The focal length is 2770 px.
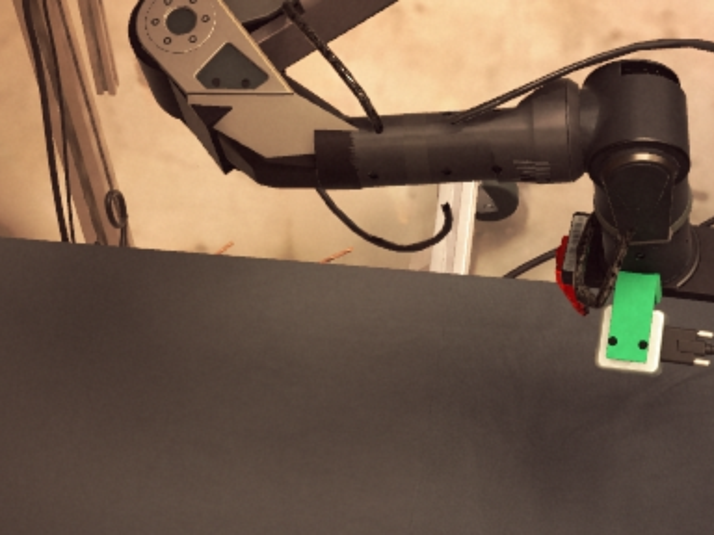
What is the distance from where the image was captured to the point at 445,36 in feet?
11.492

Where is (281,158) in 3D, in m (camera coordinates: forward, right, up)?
(1.680, -0.046, 0.066)

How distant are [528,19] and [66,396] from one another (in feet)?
5.162

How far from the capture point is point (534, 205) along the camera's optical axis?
3.319m

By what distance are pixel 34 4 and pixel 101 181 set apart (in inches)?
10.66

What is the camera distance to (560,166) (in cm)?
166.4

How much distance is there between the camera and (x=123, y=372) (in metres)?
2.061

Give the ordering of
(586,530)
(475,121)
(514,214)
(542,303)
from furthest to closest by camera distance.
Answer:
(514,214) > (542,303) > (586,530) > (475,121)

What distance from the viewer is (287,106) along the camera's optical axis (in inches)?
65.90

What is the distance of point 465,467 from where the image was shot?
1.982 m

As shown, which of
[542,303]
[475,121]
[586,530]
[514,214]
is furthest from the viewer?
[514,214]

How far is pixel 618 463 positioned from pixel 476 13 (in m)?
1.617

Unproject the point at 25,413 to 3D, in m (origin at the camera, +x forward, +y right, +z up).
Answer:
(2.046, -0.245, -0.108)

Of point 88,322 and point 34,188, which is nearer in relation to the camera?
point 88,322

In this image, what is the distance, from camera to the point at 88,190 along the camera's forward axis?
2.947 metres

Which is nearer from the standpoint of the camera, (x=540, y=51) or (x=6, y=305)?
(x=6, y=305)

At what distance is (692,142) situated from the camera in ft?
11.020

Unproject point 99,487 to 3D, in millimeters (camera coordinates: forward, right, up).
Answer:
(1999, -185, -159)

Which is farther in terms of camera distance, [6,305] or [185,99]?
[6,305]

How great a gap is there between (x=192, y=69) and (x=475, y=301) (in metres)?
0.457

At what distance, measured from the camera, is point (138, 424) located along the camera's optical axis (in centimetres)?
203.1

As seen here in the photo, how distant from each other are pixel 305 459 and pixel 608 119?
453 mm

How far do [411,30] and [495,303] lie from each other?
1480mm
